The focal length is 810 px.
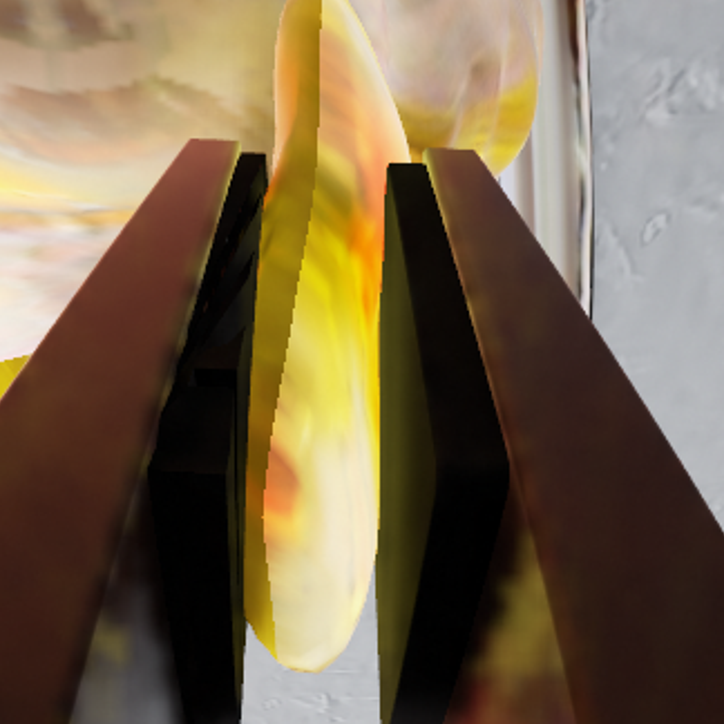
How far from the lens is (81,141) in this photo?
71 mm

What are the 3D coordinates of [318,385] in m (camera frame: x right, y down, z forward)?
(-0.003, 0.002, 0.052)

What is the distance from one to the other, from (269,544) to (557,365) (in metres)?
0.021

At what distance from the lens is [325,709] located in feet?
1.663

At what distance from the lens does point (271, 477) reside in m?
0.048

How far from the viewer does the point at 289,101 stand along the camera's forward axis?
6.2 cm

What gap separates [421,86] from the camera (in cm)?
8.7

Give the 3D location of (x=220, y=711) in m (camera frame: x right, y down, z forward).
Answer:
(-0.008, 0.021, 0.044)

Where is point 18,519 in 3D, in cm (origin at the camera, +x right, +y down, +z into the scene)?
(-1.2, 0.6, 2.7)

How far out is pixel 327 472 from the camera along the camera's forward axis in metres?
0.051

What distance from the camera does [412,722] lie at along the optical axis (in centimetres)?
4.4

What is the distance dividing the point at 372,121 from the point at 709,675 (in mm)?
51

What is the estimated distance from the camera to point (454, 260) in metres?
0.047

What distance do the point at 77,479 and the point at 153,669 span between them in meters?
0.011

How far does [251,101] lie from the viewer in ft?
0.243

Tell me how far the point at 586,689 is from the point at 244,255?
3.2cm
